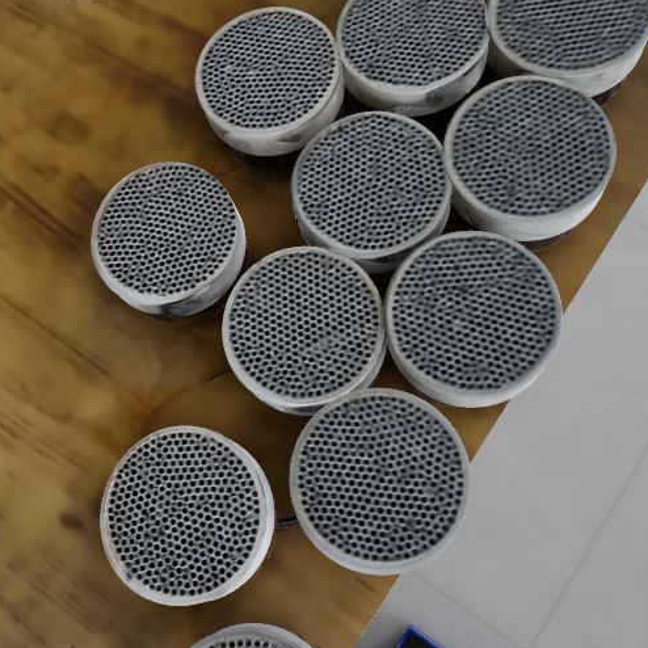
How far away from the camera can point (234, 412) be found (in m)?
0.458

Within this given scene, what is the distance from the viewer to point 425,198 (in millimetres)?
426

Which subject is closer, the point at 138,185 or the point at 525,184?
the point at 525,184

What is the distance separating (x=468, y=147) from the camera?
42.8 centimetres

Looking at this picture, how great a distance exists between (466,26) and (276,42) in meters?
0.106

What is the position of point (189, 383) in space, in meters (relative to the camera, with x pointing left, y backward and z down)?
(0.077, -0.465, 0.034)

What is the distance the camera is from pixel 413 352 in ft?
1.324

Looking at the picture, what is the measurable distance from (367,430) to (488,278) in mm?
95

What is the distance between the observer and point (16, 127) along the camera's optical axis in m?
0.524

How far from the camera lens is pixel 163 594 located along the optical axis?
1.279ft

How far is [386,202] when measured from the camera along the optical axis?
427 mm

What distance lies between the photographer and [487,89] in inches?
17.13

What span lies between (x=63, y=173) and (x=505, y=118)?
274mm

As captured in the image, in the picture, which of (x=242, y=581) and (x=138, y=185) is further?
(x=138, y=185)

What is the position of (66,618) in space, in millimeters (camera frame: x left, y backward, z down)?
(138, -439, 158)

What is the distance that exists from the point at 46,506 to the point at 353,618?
17.9 centimetres

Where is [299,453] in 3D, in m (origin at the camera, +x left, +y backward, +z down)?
(0.012, -0.397, 0.062)

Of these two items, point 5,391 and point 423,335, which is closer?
point 423,335

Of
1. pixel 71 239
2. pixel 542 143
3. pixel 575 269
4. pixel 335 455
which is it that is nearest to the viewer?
pixel 335 455

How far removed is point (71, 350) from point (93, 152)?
13.1 centimetres

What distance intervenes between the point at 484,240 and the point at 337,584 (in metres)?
0.190

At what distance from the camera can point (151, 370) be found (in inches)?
18.50

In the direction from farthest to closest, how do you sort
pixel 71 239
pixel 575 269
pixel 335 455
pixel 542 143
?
pixel 71 239 > pixel 575 269 > pixel 542 143 > pixel 335 455
